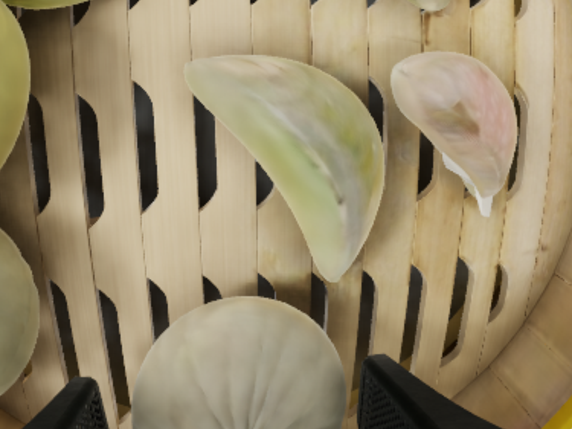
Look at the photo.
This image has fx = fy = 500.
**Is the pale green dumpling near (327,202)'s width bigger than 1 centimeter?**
Yes.

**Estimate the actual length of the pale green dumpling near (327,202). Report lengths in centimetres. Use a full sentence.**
In the real world, the longest dimension of the pale green dumpling near (327,202) is about 4.3 centimeters.

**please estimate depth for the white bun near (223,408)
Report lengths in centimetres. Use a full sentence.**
The estimated depth of the white bun near (223,408) from the camera is 9.4 centimeters.

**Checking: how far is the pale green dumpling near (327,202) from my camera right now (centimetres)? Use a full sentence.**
The distance between the camera and the pale green dumpling near (327,202) comes out to 9.4 centimeters.

